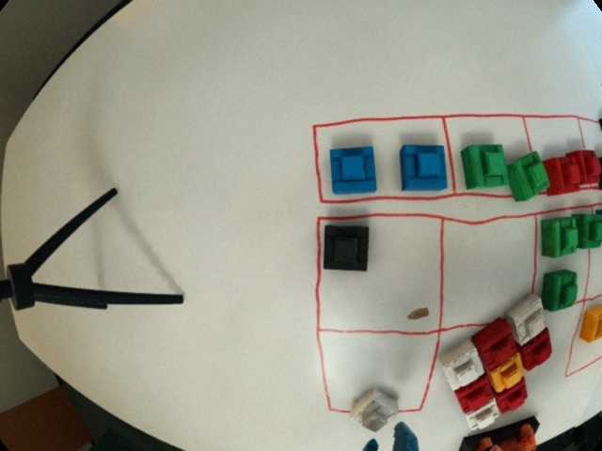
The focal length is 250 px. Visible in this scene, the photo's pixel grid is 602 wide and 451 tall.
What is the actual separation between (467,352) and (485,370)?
5.5cm

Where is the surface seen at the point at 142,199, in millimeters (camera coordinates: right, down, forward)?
(-179, -29, 249)

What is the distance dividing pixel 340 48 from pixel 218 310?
0.274 meters

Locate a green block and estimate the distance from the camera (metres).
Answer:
(524,175), 0.142 metres

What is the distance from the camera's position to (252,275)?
0.218 m

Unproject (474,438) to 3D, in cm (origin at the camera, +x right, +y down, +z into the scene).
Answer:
(19.1, 23.4, 16.2)

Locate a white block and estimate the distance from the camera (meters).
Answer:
[372,410], 0.174 meters

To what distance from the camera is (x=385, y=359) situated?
0.193m

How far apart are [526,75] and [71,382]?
0.963m

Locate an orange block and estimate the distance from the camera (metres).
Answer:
(506, 377), 0.138 metres

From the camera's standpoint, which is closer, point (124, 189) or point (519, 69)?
point (519, 69)

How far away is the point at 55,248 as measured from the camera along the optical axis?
0.162m

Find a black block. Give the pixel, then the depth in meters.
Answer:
(344, 254), 0.168 meters

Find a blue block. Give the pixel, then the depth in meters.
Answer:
(423, 161), 0.154 meters

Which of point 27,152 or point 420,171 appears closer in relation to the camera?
point 420,171

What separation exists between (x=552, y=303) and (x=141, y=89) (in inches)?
19.82

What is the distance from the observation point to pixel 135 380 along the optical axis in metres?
0.271

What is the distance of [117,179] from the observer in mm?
261

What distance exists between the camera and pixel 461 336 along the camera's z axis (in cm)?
17.6

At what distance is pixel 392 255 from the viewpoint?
0.190 m

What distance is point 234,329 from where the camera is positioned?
0.225 metres

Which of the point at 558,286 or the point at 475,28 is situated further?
the point at 475,28
